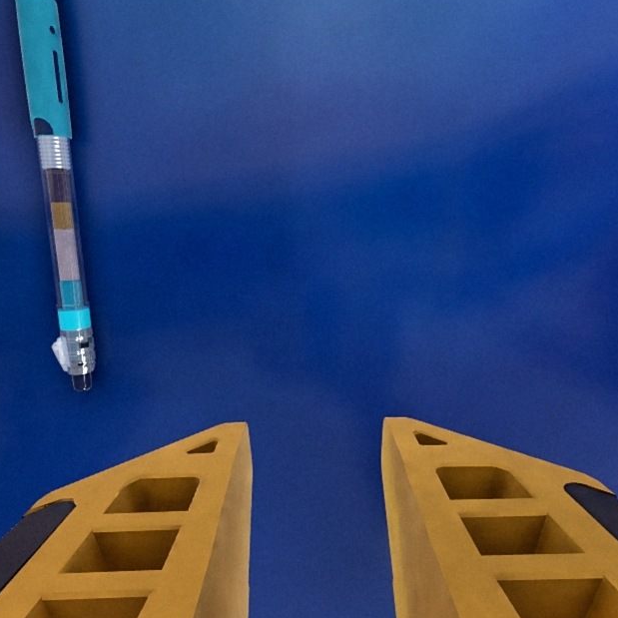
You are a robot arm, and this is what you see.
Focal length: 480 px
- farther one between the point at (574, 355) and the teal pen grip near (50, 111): The point at (574, 355)
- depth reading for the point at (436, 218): 15.8 centimeters
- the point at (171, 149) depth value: 15.6 centimeters
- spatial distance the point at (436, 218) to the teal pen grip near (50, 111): 12.5 centimeters
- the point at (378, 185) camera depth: 15.7 centimeters
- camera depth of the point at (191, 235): 16.1 centimeters
